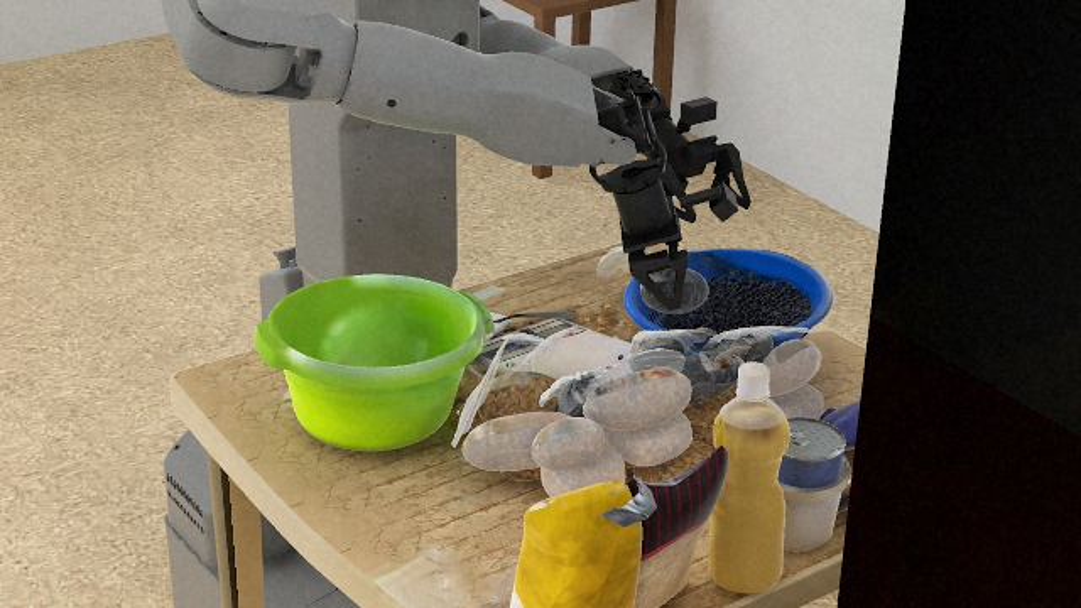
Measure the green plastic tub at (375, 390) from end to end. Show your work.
Actual span ≈ 23.6 cm
Endpoints: (265, 363), (469, 363)
Span in the image = 469 - 265 = 204 px
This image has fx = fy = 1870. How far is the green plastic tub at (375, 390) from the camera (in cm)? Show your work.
Depth = focal length × actual span / span in the image = 1870 × 23.6 / 204 = 216.3 cm
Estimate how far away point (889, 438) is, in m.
1.69
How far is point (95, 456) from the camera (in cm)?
359.1
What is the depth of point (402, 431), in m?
2.20
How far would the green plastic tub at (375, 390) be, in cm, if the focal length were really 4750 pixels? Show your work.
Depth = focal length × actual span / span in the image = 4750 × 23.6 / 204 = 549.5 cm
